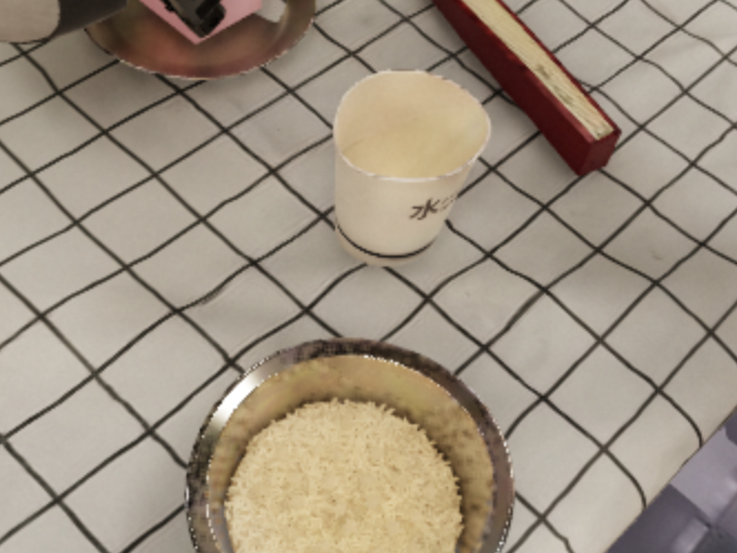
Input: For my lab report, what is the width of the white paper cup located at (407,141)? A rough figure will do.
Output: 0.07 m wide.
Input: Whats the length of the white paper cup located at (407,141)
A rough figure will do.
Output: Somewhere around 0.10 m.
